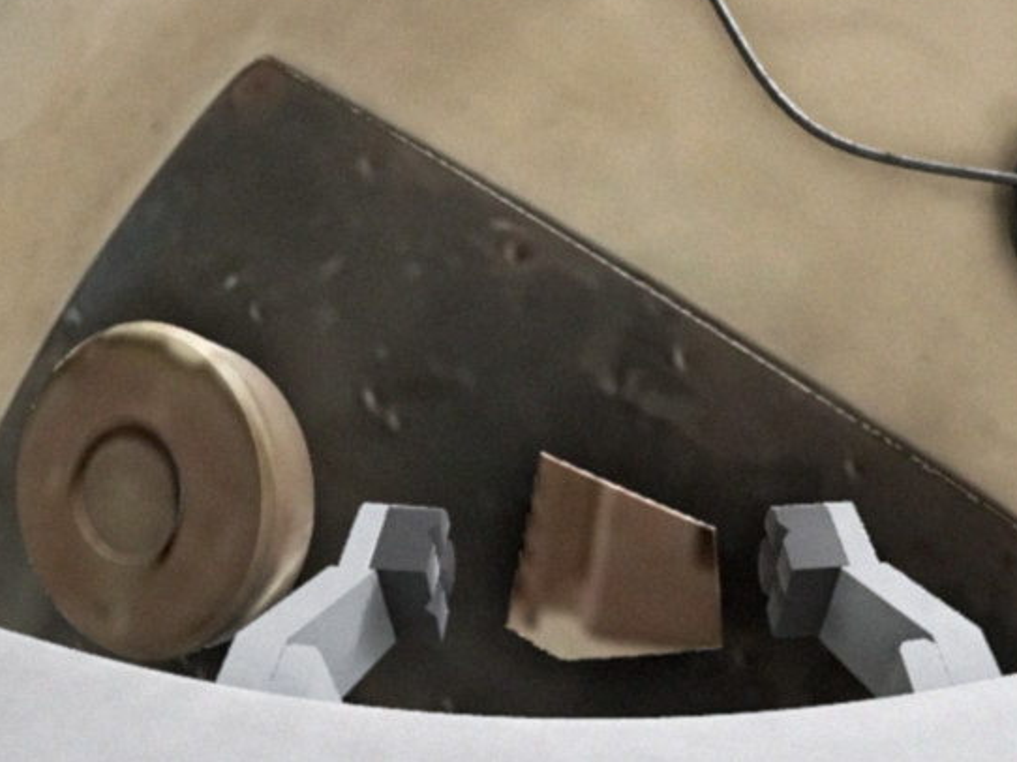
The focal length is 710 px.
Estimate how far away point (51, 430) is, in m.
0.119
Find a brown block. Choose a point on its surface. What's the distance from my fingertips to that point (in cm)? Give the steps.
Where the fingertips would meet: at (607, 531), depth: about 12.3 cm
Brown block: at (635, 563), depth: about 11.9 cm
Forward = object depth - fingertip depth = 11.9 - 12.3 = -0.4 cm
Right of the fingertips: about 0.5 cm
Down from the fingertips: about 0.5 cm
Straight-line distance = sqrt(forward^2 + right^2 + down^2) = sqrt((-0.4)^2 + 0.5^2 + 0.5^2) = 0.8 cm
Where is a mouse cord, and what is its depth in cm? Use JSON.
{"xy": [856, 151], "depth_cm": 15.9}
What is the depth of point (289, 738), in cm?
6.5
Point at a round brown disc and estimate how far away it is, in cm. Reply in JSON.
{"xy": [151, 479], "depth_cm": 11.9}
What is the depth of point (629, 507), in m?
0.122
